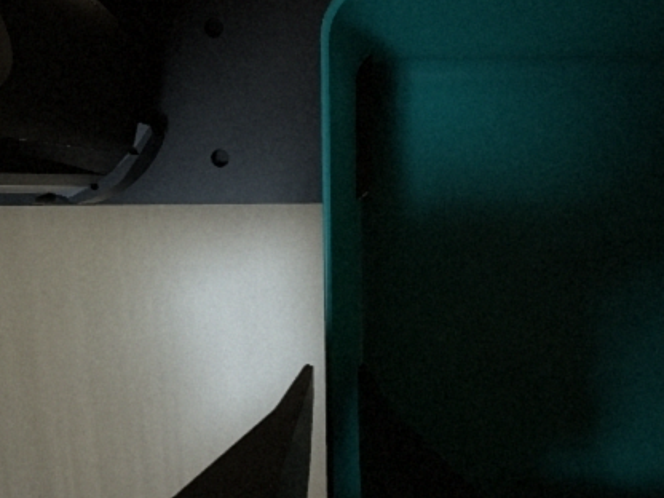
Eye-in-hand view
closer: point (393, 50) or point (385, 5) = point (385, 5)
estimated depth of point (154, 213) (m) = 0.157
measured depth of point (647, 407) (m) = 0.158
which nearer point (305, 222) vs point (221, 160) = point (221, 160)
camera-to-point (490, 248) distance (m) = 0.151
point (393, 50) distance from point (490, 248) (m) = 0.079
